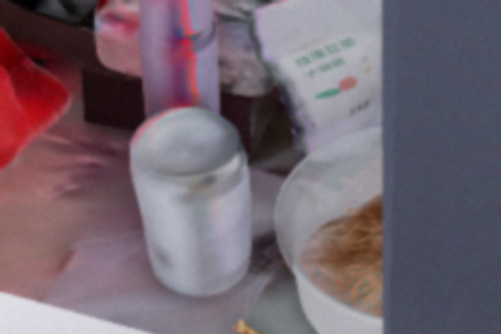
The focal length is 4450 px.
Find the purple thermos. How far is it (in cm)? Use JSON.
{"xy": [166, 61], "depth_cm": 390.6}
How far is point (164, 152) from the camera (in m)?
3.868
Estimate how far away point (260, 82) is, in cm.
401.1
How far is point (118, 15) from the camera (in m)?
3.989
